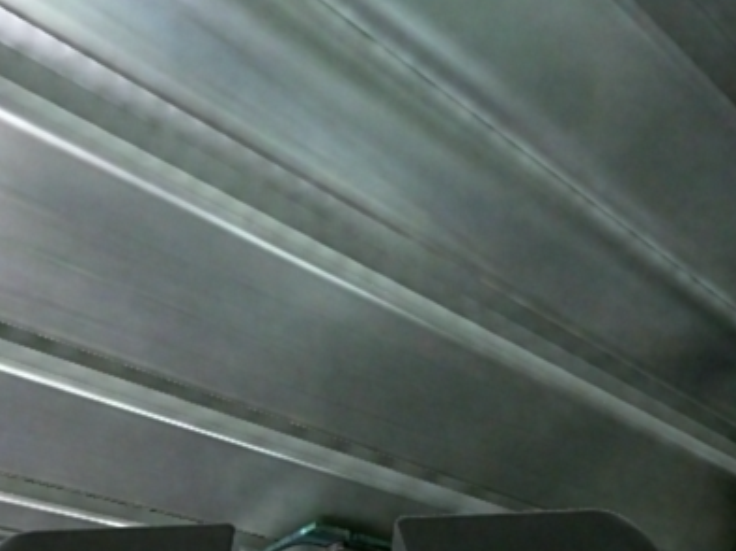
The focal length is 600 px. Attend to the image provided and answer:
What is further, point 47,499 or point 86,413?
point 47,499

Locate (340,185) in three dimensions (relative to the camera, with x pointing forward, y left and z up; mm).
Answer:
(65, 3, 10)

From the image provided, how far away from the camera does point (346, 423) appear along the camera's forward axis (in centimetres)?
9.8

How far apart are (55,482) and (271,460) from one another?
3.9cm

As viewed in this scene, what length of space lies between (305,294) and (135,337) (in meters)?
0.024

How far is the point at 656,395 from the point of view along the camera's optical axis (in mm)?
124

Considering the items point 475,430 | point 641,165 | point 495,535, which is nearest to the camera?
point 495,535

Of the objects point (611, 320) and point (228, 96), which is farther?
point (611, 320)

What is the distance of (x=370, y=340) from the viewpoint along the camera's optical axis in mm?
84

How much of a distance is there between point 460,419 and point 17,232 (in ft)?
0.233

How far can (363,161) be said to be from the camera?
0.208ft

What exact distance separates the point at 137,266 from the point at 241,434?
42 millimetres

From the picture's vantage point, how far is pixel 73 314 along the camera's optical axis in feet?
0.241

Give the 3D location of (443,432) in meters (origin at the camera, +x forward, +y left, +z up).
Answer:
(0.103, -0.012, -0.027)

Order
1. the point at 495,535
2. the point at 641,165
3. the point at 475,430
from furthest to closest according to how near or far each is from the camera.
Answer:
the point at 475,430 → the point at 641,165 → the point at 495,535

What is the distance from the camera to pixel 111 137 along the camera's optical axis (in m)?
0.061

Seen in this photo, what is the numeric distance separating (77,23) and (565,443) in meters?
0.098

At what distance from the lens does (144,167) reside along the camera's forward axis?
62 millimetres

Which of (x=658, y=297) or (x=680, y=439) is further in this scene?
(x=680, y=439)

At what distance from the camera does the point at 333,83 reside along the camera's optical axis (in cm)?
5.7

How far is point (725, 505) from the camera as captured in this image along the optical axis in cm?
13.5

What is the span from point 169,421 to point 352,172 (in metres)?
0.053

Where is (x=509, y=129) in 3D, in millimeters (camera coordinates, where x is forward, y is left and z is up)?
(64, -14, 15)
